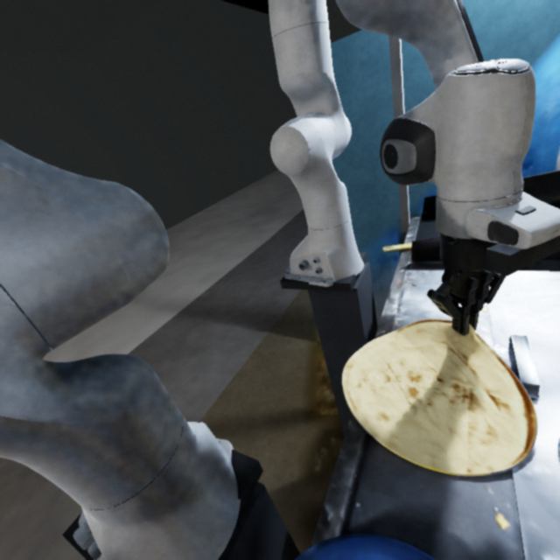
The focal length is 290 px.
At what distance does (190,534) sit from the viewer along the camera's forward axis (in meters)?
0.295

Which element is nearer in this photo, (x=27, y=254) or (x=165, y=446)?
(x=27, y=254)

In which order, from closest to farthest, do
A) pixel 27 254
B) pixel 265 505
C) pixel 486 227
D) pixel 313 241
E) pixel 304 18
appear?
1. pixel 27 254
2. pixel 486 227
3. pixel 265 505
4. pixel 304 18
5. pixel 313 241

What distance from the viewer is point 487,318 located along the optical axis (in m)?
0.533

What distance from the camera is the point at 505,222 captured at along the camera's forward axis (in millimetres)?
306

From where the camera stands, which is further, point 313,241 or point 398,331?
point 313,241

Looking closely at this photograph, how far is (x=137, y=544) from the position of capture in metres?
0.272

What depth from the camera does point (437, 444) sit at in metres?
0.368

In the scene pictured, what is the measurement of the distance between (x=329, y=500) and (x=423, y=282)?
1.660ft

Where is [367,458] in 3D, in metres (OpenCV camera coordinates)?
(0.114, 0.233, 0.380)

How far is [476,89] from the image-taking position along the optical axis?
0.926 feet

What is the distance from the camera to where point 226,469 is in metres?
0.367

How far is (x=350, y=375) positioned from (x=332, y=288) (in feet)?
0.968

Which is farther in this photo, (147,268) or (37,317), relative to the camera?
(147,268)

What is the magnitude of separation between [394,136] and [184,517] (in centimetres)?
49.3

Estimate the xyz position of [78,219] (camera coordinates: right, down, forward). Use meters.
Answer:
(-0.141, -0.043, 0.203)

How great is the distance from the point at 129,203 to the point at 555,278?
0.752 meters

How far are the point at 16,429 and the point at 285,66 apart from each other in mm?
652

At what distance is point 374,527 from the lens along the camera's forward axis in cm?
31.7

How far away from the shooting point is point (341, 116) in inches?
25.07

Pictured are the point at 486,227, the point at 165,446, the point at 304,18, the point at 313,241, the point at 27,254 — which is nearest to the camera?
the point at 27,254

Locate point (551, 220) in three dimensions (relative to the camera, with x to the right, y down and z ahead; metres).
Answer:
(0.278, -0.060, 0.296)

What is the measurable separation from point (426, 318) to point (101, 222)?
0.570 meters
